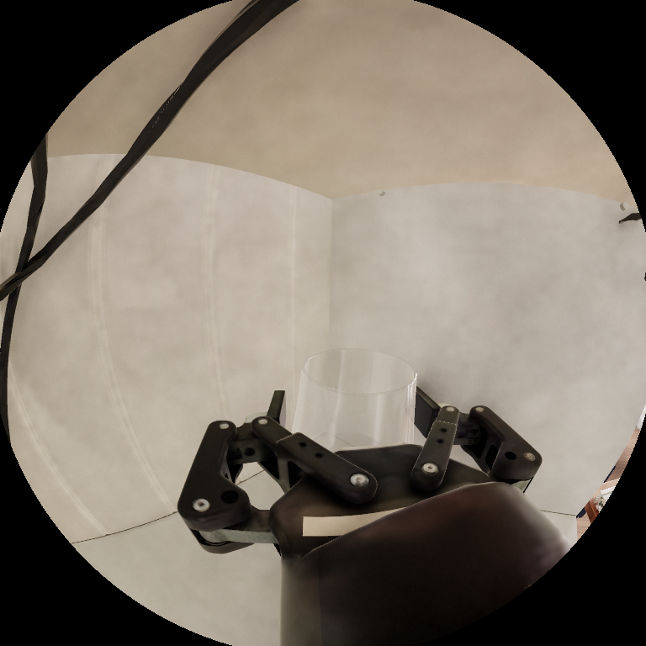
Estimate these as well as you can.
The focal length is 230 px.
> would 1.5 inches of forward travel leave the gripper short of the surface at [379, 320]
no
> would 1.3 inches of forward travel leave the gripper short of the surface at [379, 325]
no
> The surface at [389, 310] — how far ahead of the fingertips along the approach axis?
The surface at [389, 310]: 0.4 inches.
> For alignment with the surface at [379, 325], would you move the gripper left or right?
From what I can see, right.
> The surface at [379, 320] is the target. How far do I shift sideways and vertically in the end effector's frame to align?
It's 1.1 inches to the right and 2.0 inches up in the gripper's frame.
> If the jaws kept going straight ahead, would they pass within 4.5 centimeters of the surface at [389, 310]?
no
